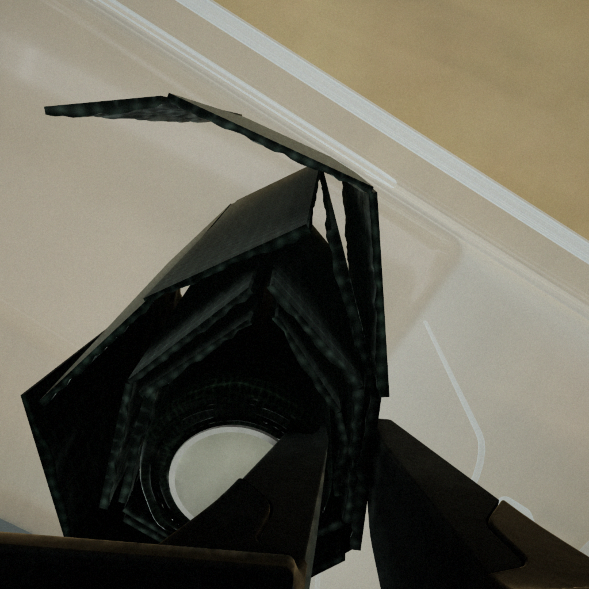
Where do I need to move, side to side and up and down, to be pointing at pixel x=132, y=326?
A: 0.05 metres to the left; 0.01 metres up
B: 0.05 metres to the right; 0.01 metres up
A
right shift needed to reach pixel x=277, y=203?
A: Yes
B: No
B
Tell the distance of the fingers tips to pixel x=106, y=374.
A: 0.18 metres
B: 0.10 metres
C: 0.06 metres
C
How far must the jaws travel forward to reach the level of pixel x=132, y=326?
A: 0.33 metres
B: 0.09 metres
C: 0.17 metres
D: 0.05 metres
D
Estimate the vertical offset, in the gripper frame, from the end-effector axis to pixel x=277, y=203.
A: 0.04 metres down
B: 0.04 metres up
B
